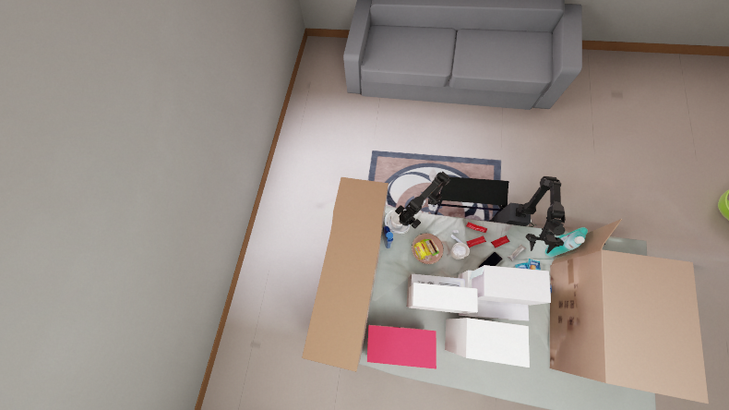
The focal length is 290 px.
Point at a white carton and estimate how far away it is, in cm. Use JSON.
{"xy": [507, 345], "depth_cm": 149.2}
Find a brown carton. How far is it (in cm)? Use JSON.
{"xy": [352, 267], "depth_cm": 167.7}
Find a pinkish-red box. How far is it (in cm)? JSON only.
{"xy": [397, 340], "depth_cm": 165.6}
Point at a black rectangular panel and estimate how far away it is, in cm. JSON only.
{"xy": [498, 196], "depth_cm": 236.3}
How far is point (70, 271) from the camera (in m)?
1.277
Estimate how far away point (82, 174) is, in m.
1.260
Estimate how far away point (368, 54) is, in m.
2.862
